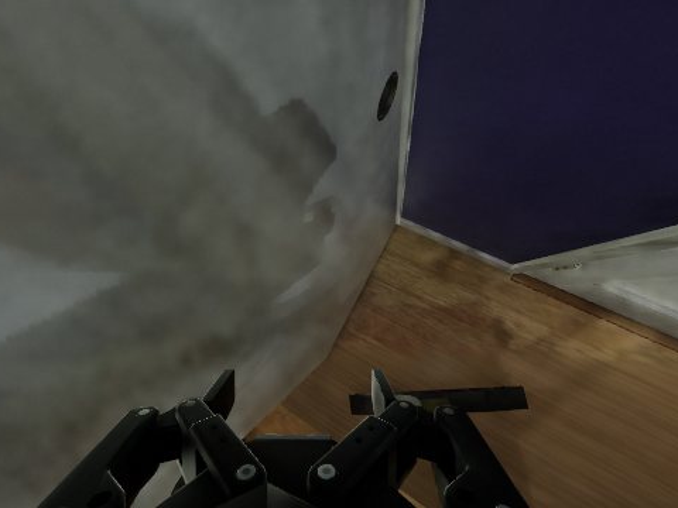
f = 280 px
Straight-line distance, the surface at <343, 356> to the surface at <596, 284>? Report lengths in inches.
Around 36.4 inches.

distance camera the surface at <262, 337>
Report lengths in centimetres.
I'd say 37.5 centimetres.

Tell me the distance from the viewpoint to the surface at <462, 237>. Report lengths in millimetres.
Close to 1082 millimetres.

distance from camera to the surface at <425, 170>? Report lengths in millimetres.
The depth is 699 millimetres.

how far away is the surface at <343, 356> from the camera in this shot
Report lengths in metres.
Looks like 1.249 metres.

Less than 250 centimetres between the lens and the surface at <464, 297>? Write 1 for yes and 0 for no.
1

